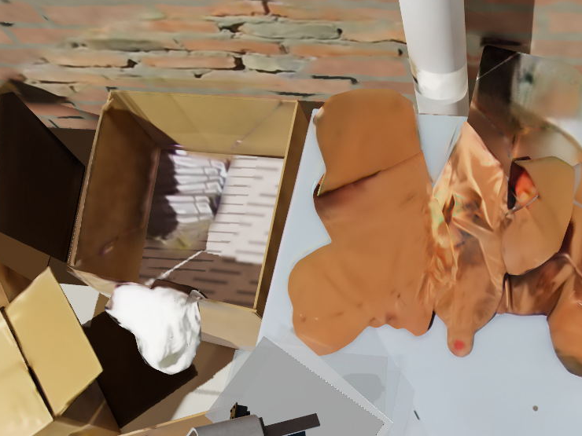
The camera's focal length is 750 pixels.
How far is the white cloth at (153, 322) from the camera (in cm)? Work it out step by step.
Actual size ≈ 15.1 cm
Endpoints: (140, 353), (171, 281)
Size in pixels = √((171 - 140)² + (353 - 281)²) = 78 px
Depth = focal length · actual size / size in pixels = 750 · 15.1 / 78 = 145.2 cm
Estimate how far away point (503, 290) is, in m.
1.197
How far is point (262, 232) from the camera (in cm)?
175.5
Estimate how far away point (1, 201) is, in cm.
172.7
